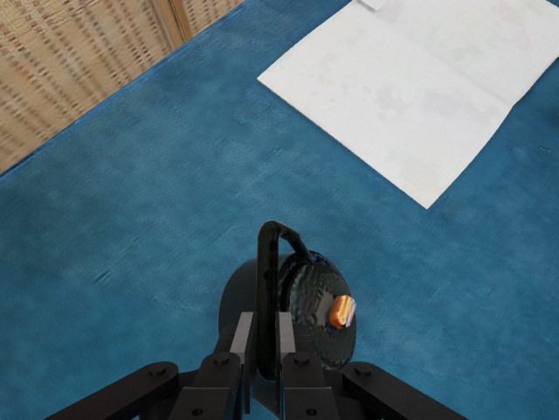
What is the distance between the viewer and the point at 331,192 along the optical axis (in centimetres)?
32.9

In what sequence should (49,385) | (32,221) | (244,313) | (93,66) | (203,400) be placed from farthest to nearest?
(93,66), (32,221), (49,385), (244,313), (203,400)

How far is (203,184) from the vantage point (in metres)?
0.332

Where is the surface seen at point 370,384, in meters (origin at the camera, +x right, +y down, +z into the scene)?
(0.025, 0.049, 0.098)

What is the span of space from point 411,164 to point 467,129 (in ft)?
0.231

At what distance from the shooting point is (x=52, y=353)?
28.3cm

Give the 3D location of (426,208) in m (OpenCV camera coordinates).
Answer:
(0.135, -0.001, 0.322)

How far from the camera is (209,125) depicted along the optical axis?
0.353 meters

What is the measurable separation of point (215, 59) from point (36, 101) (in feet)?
1.571

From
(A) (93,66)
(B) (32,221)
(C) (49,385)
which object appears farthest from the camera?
(A) (93,66)

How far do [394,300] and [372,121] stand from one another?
0.173 m

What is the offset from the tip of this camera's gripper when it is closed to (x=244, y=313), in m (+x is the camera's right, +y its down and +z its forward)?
(-0.009, -0.011, 0.001)

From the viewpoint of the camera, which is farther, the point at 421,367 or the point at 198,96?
the point at 198,96

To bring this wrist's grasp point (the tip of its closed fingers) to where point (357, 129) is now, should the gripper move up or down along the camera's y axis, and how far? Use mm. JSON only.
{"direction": "up", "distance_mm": 134}

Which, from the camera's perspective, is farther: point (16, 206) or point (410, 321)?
point (16, 206)

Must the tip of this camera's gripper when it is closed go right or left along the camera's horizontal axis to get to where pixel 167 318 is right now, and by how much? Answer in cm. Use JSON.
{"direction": "left", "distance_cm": 8.8}

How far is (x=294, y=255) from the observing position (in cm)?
21.8

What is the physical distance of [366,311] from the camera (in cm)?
29.4

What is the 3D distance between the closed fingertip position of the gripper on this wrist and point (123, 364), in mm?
191

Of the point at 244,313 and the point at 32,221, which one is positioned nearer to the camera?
the point at 244,313

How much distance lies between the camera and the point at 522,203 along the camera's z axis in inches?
12.82

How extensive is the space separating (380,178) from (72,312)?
29.5 cm

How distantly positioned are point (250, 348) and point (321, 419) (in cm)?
4.8

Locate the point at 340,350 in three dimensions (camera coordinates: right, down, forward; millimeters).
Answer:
(37, 86, 217)

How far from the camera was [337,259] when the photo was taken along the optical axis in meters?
0.308

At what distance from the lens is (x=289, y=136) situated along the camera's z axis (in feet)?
1.144

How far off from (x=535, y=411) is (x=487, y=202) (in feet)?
0.561
